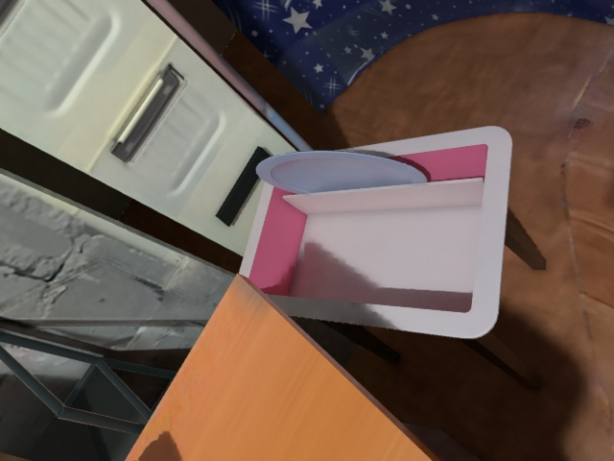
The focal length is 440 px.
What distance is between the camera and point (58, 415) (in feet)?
1.52

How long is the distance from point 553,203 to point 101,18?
40.64 inches

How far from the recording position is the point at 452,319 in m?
0.54

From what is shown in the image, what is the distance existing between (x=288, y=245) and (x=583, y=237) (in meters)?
0.69

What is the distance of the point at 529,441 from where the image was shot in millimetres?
913

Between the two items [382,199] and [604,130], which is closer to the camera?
[382,199]

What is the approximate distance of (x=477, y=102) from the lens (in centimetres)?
131.3

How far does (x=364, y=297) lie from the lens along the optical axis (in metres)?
0.74

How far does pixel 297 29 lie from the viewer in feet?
4.69

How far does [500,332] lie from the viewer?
3.368 ft

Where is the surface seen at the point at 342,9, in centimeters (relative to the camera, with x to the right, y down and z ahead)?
(11.5, -72.8, 143.7)

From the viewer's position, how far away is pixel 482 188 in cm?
63.3

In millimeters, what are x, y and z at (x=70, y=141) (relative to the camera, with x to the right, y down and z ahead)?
(-360, -135, 664)

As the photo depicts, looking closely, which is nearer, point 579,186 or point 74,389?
point 74,389

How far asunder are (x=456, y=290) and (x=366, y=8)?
115.2 centimetres

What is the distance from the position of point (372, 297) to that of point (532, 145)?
73.2 cm

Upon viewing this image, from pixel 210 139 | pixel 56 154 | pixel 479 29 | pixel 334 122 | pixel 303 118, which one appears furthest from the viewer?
pixel 303 118

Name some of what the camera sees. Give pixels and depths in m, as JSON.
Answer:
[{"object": "white pink container", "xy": [399, 283], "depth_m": 0.713}, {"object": "small furniture", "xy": [492, 352], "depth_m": 0.729}]
